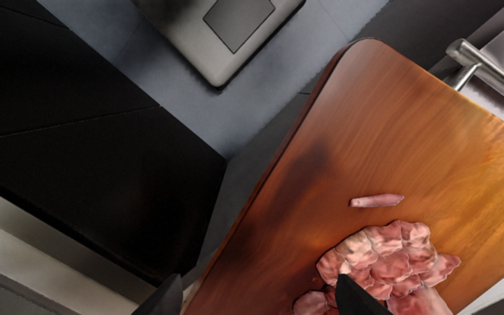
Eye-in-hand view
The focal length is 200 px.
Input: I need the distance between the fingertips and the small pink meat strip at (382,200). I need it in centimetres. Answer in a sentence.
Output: From the fingertips, the distance to the small pink meat strip at (382,200) comes to 15.4 cm.
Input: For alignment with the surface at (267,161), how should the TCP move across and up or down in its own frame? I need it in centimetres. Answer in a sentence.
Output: In the end effector's frame, pointing the fingers straight at the surface at (267,161) calls for a shift of 3.8 cm right and 9.9 cm down.
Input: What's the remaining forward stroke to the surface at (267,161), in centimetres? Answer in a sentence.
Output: Counting only the direction the gripper points, the surface at (267,161) is ahead of the jaw tips by 42.7 cm.
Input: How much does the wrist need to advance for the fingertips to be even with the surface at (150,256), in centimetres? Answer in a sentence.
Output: The surface at (150,256) lies ahead of the gripper tips, along the gripper axis, by 20.5 cm.
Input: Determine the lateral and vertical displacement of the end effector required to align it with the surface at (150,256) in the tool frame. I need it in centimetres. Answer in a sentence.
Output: To center the surface at (150,256) on the tool axis, the gripper moves 18.0 cm left and 19.3 cm down.
